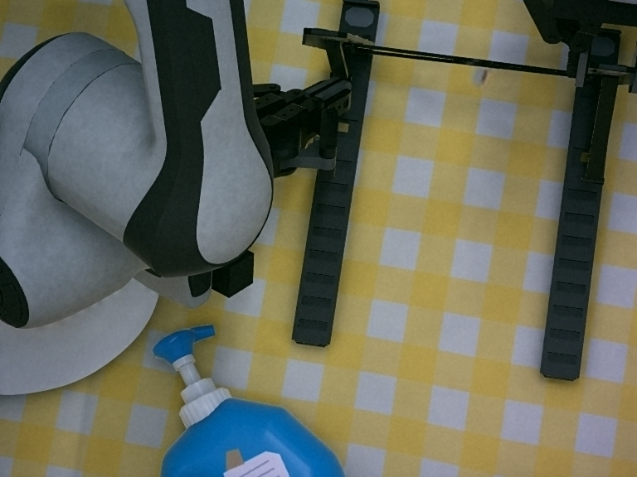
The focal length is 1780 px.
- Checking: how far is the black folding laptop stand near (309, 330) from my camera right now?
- 1.32 metres.
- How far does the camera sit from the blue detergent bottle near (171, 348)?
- 1.29 metres.
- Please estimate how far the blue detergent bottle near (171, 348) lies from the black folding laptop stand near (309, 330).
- 0.11 metres.
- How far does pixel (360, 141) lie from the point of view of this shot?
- 1.35 metres.
